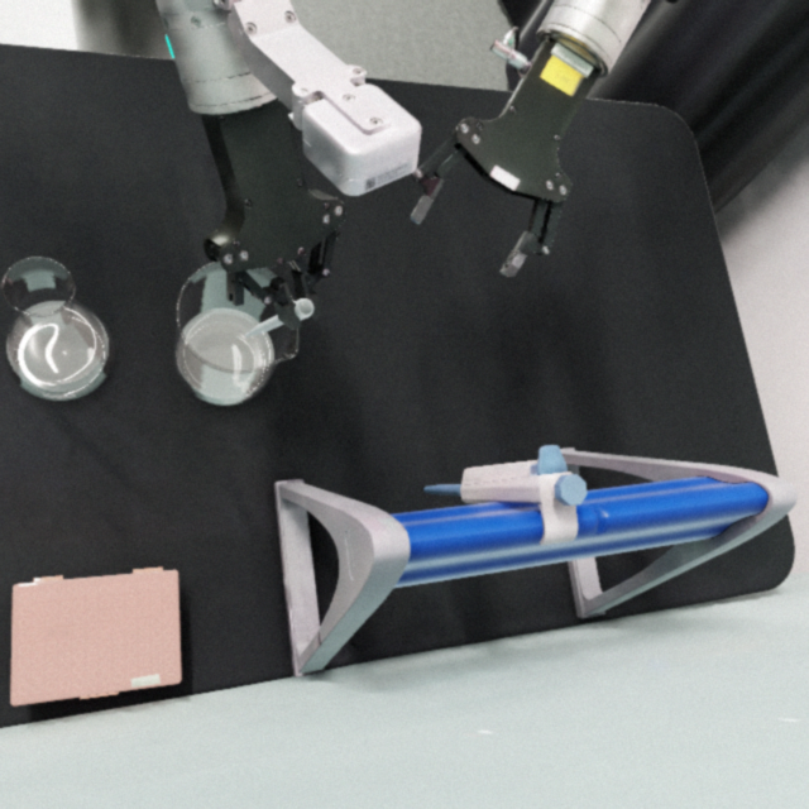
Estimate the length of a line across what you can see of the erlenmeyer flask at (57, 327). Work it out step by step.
Actual size ~ 7.7 cm
Edge pixels: (7, 330), (107, 326)
Size in the image = sqrt((107 - 7)**2 + (330 - 326)**2) = 100 px
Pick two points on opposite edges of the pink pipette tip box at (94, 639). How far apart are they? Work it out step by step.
Actual size ~ 8.4 cm
Edge pixels: (89, 577), (99, 696)
Size in the image = sqrt((99 - 89)**2 + (696 - 577)**2) = 119 px
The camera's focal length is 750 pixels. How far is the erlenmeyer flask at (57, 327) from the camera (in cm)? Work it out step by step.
Depth = focal length * actual size / size in the image = 750 * 7.7 / 100 = 57.8 cm
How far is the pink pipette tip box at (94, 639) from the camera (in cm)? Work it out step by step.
Depth = focal length * actual size / size in the image = 750 * 8.4 / 119 = 52.9 cm
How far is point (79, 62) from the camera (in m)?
0.71
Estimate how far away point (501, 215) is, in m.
0.83
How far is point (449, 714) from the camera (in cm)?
36.3
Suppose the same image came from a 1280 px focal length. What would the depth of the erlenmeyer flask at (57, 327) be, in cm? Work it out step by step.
Depth = focal length * actual size / size in the image = 1280 * 7.7 / 100 = 98.6 cm
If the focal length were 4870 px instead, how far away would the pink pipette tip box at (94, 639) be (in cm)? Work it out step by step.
Depth = focal length * actual size / size in the image = 4870 * 8.4 / 119 = 343.8 cm
